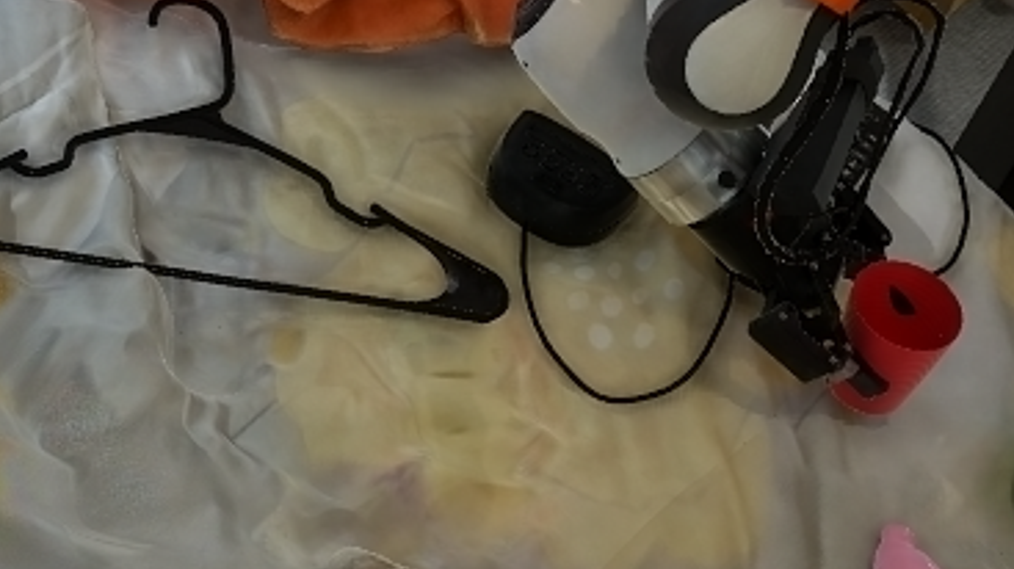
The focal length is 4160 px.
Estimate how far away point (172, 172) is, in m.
2.722
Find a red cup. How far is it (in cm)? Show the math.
Location: (893, 346)
Opposite edges: (838, 397), (931, 273)
Size in pixels = √((931 - 838)² + (397 - 273)²) = 155 px
Actual size ≈ 10.2 cm
Distance from the camera = focal length · actual size / size in pixels = 4160 · 10.2 / 155 = 273.8 cm
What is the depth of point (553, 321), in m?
2.728
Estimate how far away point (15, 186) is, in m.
2.632
